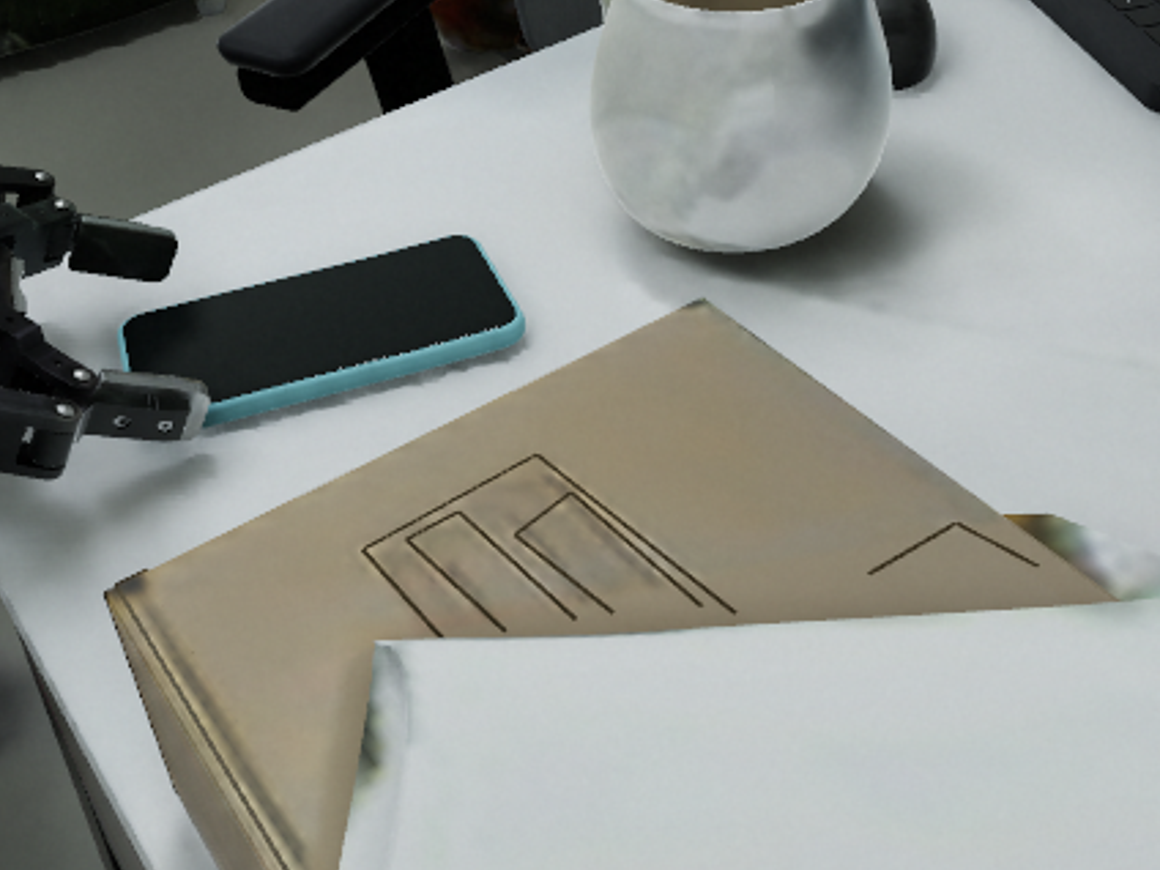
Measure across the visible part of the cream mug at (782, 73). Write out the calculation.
Real span ≈ 11.0 cm
Edges: (591, 73), (891, 73)
Apparent span = 891 - 591 = 300 px
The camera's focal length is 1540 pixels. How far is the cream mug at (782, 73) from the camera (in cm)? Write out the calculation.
Depth = focal length * real span / apparent span = 1540 * 11.0 / 300 = 56.5 cm
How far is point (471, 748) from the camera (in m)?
0.290
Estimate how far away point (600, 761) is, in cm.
28.5
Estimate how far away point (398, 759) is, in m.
0.310
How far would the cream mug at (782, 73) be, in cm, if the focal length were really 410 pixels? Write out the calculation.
Depth = focal length * real span / apparent span = 410 * 11.0 / 300 = 15.0 cm
